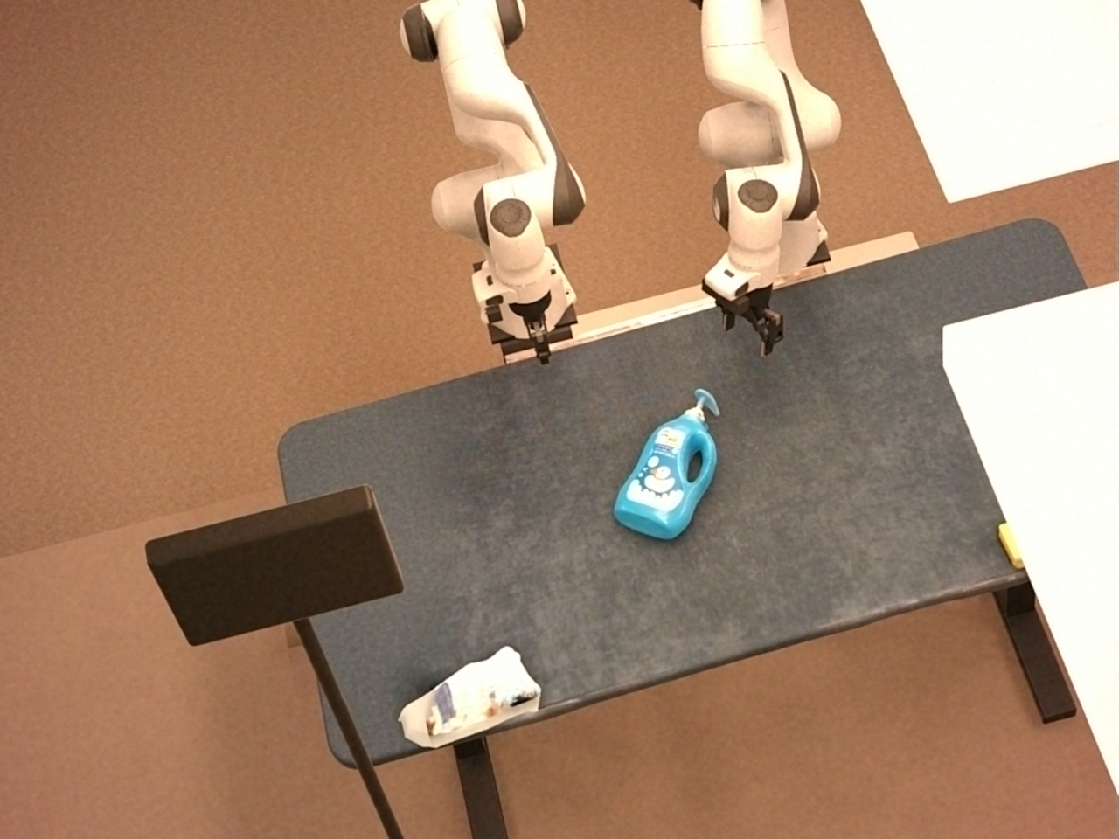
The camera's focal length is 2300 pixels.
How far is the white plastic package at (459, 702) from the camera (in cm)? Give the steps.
Real size ≈ 23.0 cm
Edge pixels: (403, 725), (528, 676)
Size in the image = √((528 - 403)² + (725 - 676)²) = 134 px
Distance = focal length · real size / size in the image = 2300 · 23.0 / 134 = 394.8 cm
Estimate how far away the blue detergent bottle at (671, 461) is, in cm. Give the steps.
Real size ≈ 13.4 cm
Edge pixels: (645, 447), (709, 481)
Size in the image = √((709 - 645)² + (481 - 447)²) = 72 px
Distance = focal length · real size / size in the image = 2300 · 13.4 / 72 = 428.1 cm
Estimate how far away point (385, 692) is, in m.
3.99
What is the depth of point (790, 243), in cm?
435.9
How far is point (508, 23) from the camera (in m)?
3.99
